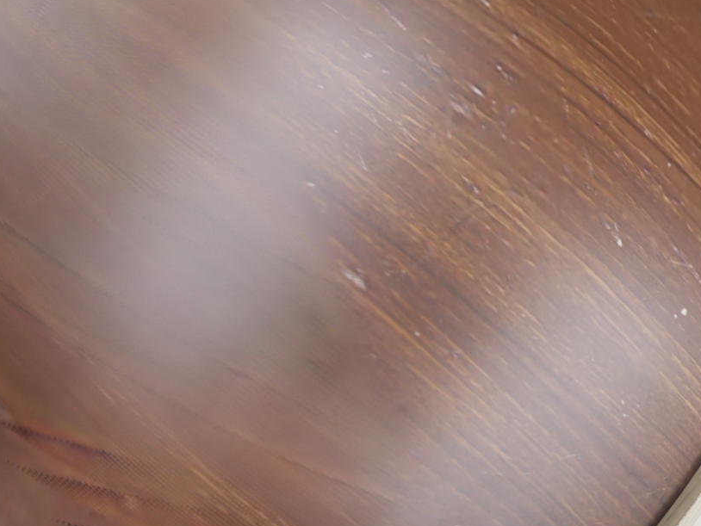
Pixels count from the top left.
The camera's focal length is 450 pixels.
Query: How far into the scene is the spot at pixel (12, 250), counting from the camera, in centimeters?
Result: Approx. 16.5 cm
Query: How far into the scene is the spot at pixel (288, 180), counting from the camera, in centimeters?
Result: Approx. 16.8 cm
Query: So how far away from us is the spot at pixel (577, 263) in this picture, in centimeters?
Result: Approx. 16.4 cm
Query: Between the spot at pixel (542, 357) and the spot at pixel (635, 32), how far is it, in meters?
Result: Approx. 0.171 m
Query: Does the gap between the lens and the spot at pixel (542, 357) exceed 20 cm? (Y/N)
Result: N
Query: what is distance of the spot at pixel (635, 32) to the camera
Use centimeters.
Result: Approx. 18.0 cm
